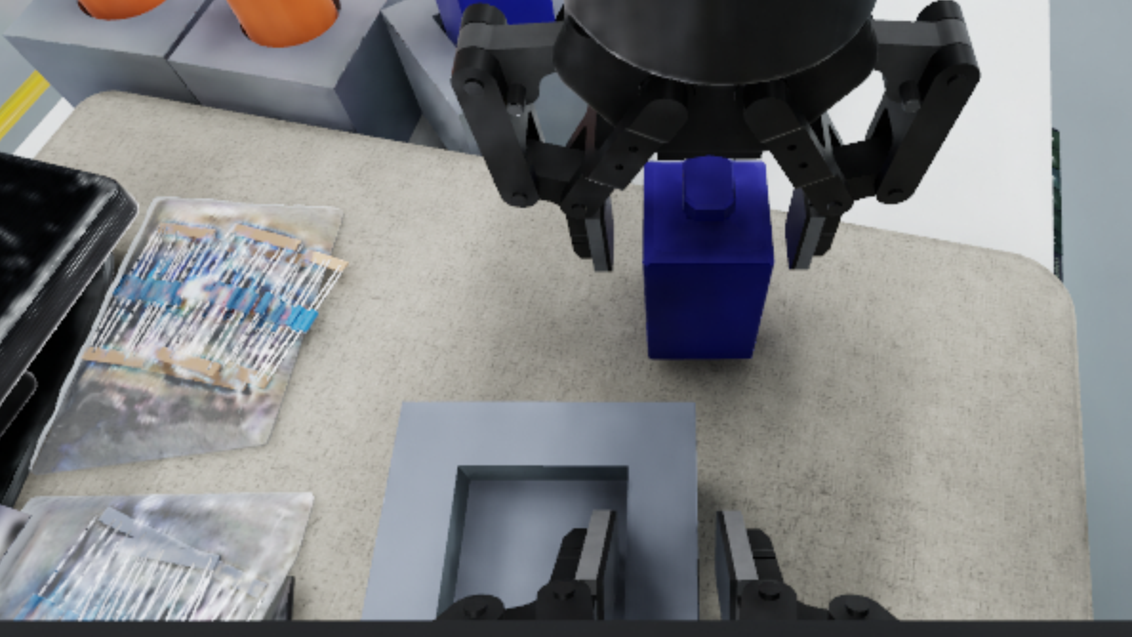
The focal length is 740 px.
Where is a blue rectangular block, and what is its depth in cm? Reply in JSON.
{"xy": [690, 288], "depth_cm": 26.1}
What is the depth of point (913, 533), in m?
0.279
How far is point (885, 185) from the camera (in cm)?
22.9
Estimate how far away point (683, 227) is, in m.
0.249
